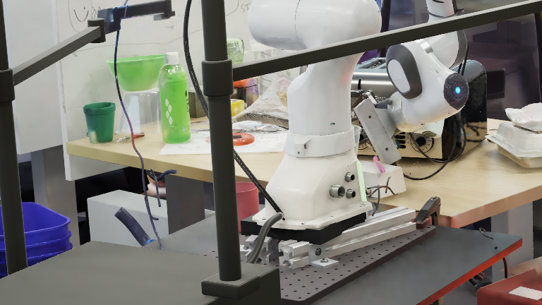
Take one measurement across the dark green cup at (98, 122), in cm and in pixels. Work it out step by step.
True size ~ 6.4 cm
Endpoints: (86, 124), (114, 121)
Size in pixels = sqrt((114 - 86)**2 + (124 - 121)**2) = 28 px
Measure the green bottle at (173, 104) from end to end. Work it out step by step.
True size ~ 21.2 cm
Endpoints: (171, 52), (176, 143)
Size in pixels = sqrt((176 - 171)**2 + (143 - 52)**2) = 91 px
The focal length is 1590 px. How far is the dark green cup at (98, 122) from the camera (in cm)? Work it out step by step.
Depth = focal length * true size / size in pixels = 1590 * 6.4 / 28 = 363.4 cm
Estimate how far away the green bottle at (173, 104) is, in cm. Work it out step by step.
Depth = focal length * true size / size in pixels = 1590 * 21.2 / 91 = 370.4 cm
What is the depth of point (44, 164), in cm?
432.0
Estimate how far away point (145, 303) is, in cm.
231.0
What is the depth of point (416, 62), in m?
3.113
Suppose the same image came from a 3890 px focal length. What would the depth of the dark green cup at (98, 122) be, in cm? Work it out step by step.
Depth = focal length * true size / size in pixels = 3890 * 6.4 / 28 = 889.1 cm
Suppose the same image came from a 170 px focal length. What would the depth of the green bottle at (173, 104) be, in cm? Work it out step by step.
Depth = focal length * true size / size in pixels = 170 * 21.2 / 91 = 39.6 cm
